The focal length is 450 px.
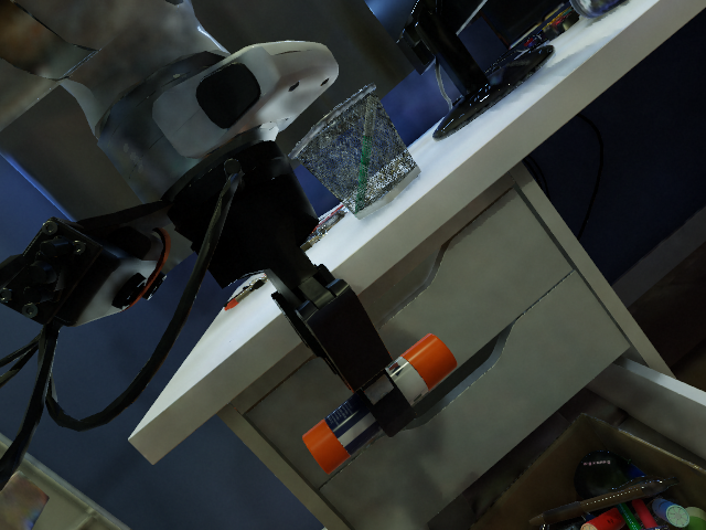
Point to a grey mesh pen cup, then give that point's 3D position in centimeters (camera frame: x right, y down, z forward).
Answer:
(386, 198), at (3.6, -7.1, 48.2)

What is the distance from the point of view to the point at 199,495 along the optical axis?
46.19 inches

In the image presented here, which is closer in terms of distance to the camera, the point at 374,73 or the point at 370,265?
the point at 370,265

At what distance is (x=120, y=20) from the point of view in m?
0.17

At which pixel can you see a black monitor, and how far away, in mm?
(409,25), 751 mm

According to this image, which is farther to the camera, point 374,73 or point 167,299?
point 167,299

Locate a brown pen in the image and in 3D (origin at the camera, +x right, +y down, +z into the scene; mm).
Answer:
[644,486], at (250, 190, 393)

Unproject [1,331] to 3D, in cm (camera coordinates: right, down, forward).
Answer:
(-83.6, 15.9, 106.1)

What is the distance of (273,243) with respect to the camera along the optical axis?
0.765 ft

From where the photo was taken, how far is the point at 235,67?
0.634ft

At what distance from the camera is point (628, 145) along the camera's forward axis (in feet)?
4.04

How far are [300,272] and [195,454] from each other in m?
1.11

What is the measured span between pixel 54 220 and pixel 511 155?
347mm

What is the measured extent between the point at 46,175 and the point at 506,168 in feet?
3.08

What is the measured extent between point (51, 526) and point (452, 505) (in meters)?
0.85

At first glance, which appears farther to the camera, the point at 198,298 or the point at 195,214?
the point at 198,298

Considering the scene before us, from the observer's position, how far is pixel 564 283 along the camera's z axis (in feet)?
1.44

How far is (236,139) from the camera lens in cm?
22.9

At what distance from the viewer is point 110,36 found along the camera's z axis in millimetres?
182

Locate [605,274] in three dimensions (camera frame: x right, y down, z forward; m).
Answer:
(0.698, 0.026, 1.265)
